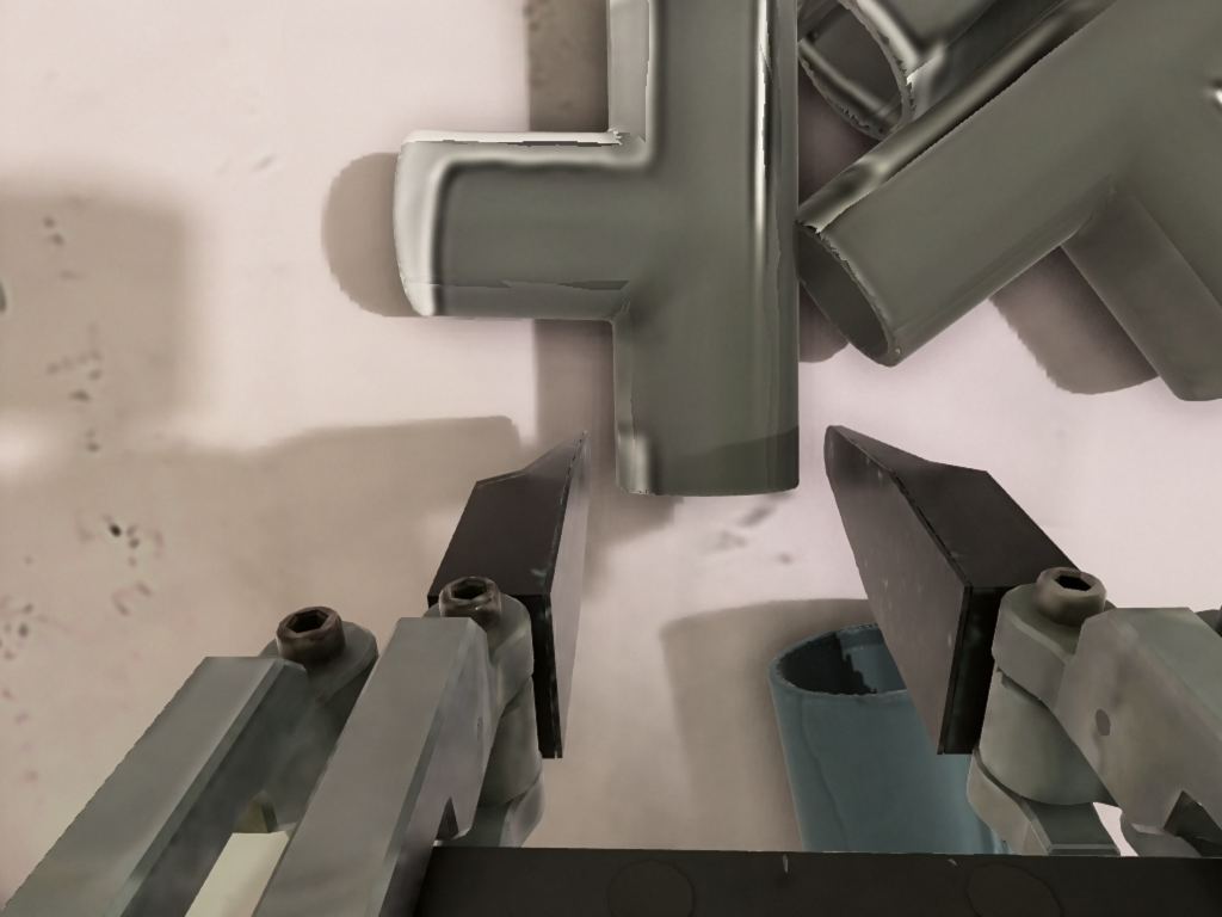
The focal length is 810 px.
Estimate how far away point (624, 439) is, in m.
0.13
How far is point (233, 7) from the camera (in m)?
0.15
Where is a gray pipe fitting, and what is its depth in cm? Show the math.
Location: (717, 142)
Opposite edges: (396, 249), (798, 247)
Span in the image = sqrt((798 - 396)^2 + (249 - 247)^2) = 402 px
Actual span ≈ 6.3 cm
Distance = focal length * actual span / span in the image = 810 * 6.3 / 402 = 12.7 cm
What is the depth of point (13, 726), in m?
0.17
